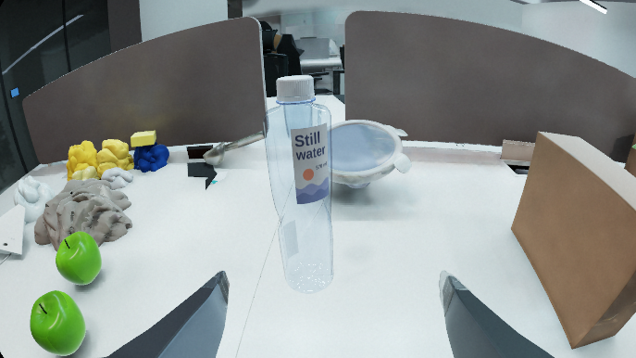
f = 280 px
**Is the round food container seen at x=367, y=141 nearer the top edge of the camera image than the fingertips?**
yes

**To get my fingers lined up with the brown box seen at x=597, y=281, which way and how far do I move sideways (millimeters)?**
265 millimeters to the right

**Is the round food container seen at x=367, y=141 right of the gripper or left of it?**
right

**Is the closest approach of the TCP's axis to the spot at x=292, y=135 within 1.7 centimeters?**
no

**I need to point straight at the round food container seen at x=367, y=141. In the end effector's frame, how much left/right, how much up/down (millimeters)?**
47 millimeters to the right, then 69 millimeters down

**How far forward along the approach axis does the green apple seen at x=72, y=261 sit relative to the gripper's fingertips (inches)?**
3.9 inches

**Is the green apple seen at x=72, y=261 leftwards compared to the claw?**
yes

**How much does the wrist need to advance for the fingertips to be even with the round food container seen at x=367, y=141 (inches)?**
15.4 inches

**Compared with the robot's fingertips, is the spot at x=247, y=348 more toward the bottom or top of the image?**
bottom

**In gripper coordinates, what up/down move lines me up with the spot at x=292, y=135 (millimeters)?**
21 millimeters up

